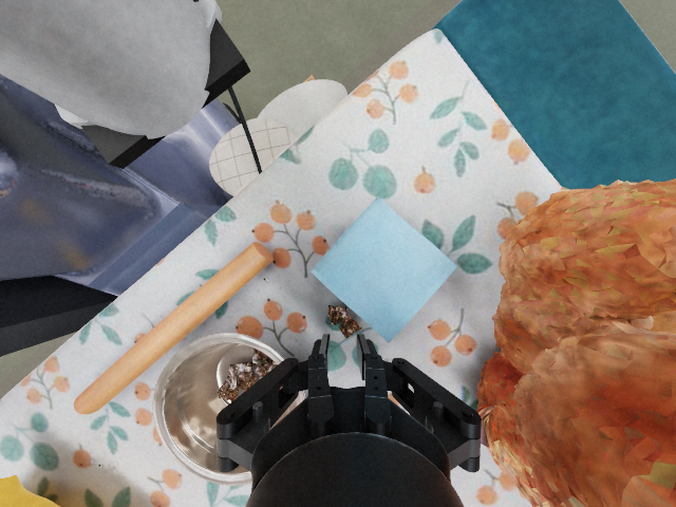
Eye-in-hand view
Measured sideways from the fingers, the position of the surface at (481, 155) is 138mm right.
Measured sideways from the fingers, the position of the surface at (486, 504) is 156mm right.
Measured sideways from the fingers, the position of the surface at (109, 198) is 335mm left.
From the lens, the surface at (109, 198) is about 286mm away.
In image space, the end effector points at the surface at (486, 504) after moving down.
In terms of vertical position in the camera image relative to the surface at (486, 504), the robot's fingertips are further up.
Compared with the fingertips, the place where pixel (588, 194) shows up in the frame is higher.
